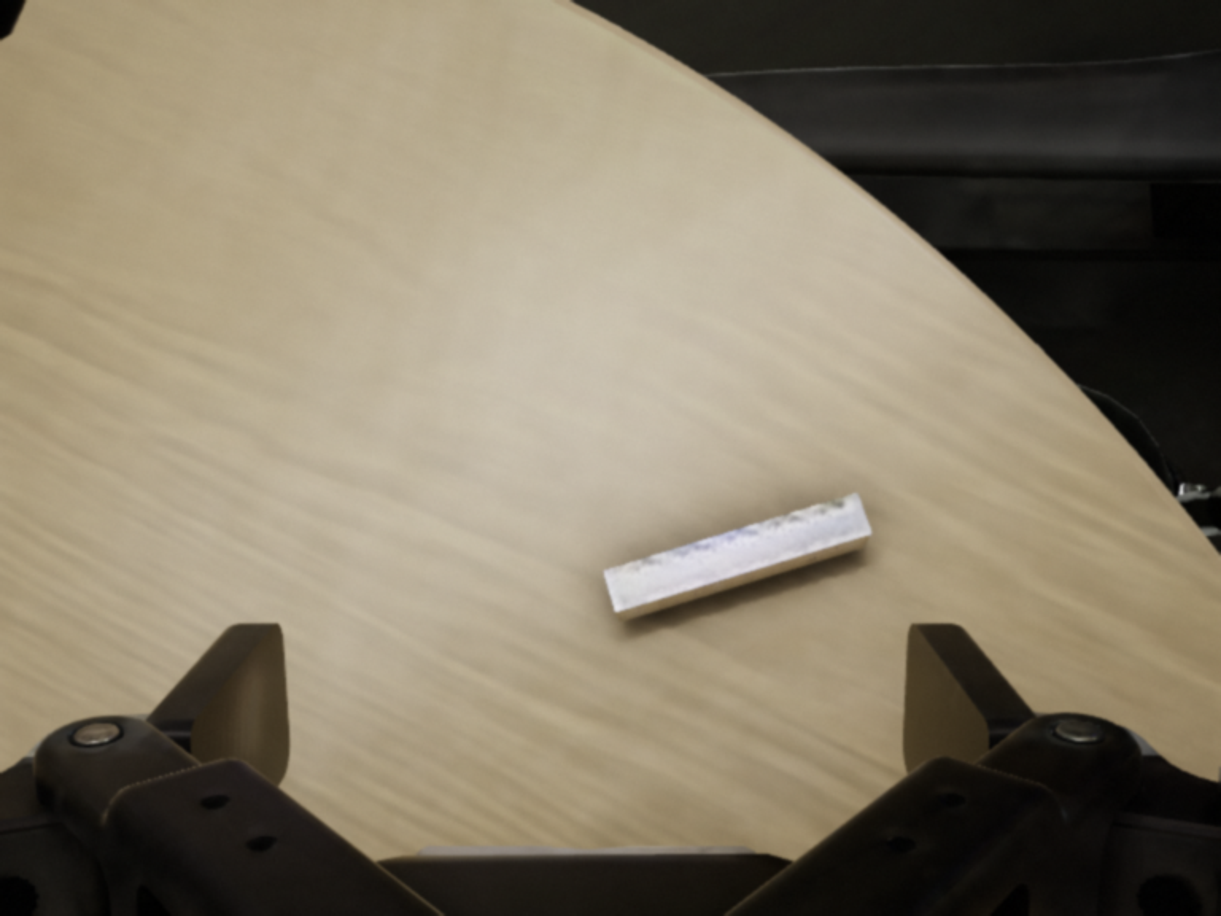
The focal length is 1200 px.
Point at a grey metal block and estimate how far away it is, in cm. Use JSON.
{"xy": [692, 562], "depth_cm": 26.2}
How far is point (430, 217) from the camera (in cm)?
30.2
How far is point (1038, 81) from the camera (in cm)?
39.4
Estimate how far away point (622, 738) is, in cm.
26.9
